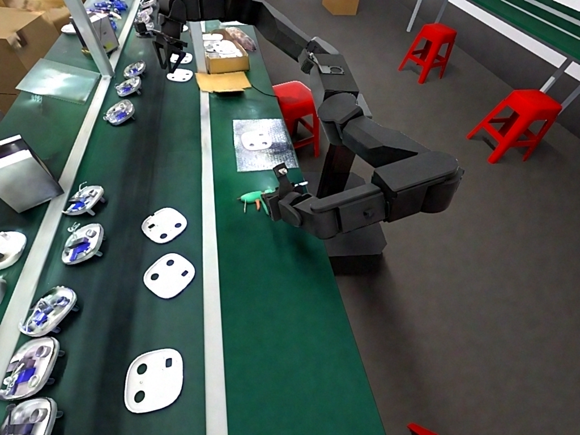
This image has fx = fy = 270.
1. Tell me the distance between the camera and the brown cardboard sheet at x=222, y=85. Tell me briefly.
It's roughly 1.27 m from the lens.
2. Could you estimate how far the black box-shaped machine at x=24, y=191 is from the camera? Tell me briefly.
Approximately 0.74 m.
3. Please compute the straight-line distance between the brown cardboard sheet at x=222, y=85 and the glossy plastic sheet at x=42, y=82. Tell me briefly.
Around 0.76 m, point to point.
4. Let me know the depth of pixel x=234, y=37. Tell me briefly.
The camera is 1.58 m from pixel x=234, y=37.
